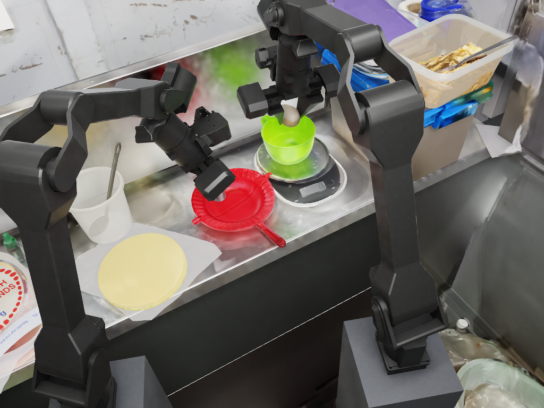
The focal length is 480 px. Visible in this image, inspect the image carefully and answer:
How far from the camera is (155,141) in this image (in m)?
0.773

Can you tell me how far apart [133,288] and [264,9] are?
1.686 feet

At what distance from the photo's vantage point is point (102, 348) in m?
0.626

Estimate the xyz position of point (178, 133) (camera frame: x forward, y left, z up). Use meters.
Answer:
(0.772, 0.150, 0.113)

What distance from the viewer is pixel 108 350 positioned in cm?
139.4

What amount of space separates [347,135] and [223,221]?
35.7 centimetres

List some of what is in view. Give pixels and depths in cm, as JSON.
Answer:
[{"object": "yellow dough round", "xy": [142, 271], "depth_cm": 85.2}, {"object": "red dough press", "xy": [245, 193], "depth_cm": 98.1}]

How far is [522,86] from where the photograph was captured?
3.101 feet

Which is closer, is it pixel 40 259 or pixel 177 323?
pixel 40 259

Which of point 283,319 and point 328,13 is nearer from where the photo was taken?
point 328,13

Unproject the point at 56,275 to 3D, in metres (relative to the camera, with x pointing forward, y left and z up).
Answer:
(0.545, 0.243, -0.081)

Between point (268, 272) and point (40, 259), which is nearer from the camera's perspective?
point (40, 259)

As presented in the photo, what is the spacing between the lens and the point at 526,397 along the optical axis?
123.9cm

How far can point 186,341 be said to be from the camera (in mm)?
1566

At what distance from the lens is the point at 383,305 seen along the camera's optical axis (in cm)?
63.5

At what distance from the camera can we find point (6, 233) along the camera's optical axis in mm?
859

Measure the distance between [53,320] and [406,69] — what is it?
0.510 m

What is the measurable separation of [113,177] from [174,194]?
0.475 feet
